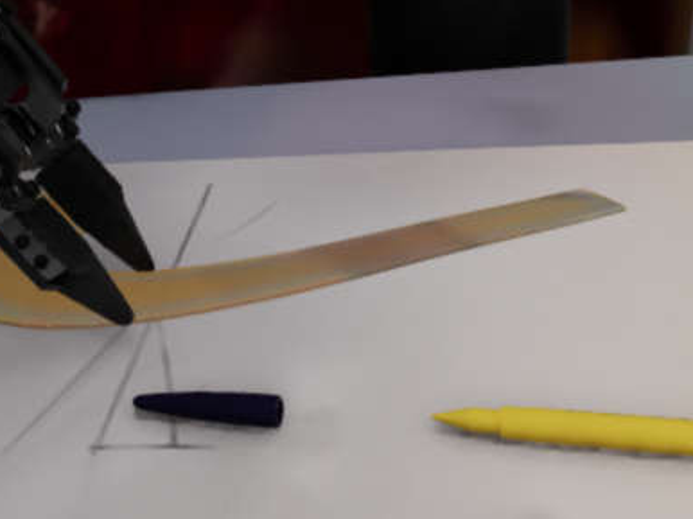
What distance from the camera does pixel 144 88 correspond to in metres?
1.049

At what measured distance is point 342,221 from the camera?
1.446 ft

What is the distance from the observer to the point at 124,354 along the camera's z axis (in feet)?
1.222

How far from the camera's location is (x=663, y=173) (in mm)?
451

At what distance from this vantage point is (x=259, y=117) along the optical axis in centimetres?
54.6

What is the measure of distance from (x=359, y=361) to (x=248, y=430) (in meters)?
0.050

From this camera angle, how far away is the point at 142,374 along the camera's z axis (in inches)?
14.24

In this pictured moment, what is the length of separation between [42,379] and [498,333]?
168mm

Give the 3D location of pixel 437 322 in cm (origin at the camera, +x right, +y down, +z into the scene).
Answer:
(3.3, 2.3, 37.4)

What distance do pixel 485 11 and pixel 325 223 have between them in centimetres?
21.7

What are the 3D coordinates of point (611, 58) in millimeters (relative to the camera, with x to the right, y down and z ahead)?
(266, -204, 1032)

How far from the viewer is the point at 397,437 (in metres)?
0.325

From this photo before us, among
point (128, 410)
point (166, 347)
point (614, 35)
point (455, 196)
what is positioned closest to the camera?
point (128, 410)

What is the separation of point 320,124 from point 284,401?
223 millimetres

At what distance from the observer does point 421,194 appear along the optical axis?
1.490ft

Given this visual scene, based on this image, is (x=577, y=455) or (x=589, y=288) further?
(x=589, y=288)

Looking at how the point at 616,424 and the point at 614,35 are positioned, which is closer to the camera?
the point at 616,424
